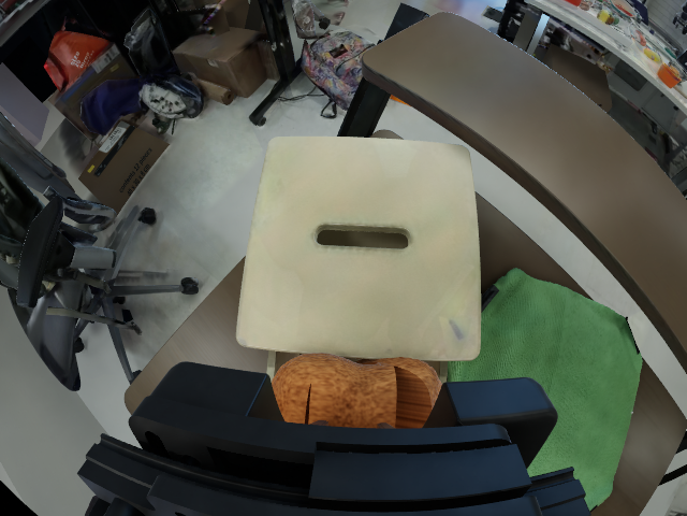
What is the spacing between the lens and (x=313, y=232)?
19.4 centimetres

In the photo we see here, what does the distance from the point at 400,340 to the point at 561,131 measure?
20.4 cm

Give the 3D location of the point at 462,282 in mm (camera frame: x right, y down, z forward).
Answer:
(72, 15, 181)

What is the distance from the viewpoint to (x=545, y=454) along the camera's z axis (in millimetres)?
231

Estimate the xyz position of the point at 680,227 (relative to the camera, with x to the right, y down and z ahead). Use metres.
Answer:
(0.304, -0.028, 0.164)

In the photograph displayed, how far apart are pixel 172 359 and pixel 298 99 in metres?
1.296

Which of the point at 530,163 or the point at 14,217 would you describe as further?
the point at 14,217

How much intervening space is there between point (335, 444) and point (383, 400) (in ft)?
0.347

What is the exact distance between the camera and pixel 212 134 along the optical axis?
4.131ft

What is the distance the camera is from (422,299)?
18.0cm

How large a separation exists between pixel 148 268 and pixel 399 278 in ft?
3.981

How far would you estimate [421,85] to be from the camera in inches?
8.14

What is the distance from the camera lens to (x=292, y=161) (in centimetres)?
21.0

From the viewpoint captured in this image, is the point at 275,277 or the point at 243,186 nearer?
the point at 275,277

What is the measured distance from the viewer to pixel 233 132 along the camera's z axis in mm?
1251

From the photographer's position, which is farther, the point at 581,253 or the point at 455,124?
the point at 581,253

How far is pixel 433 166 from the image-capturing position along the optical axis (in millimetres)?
204
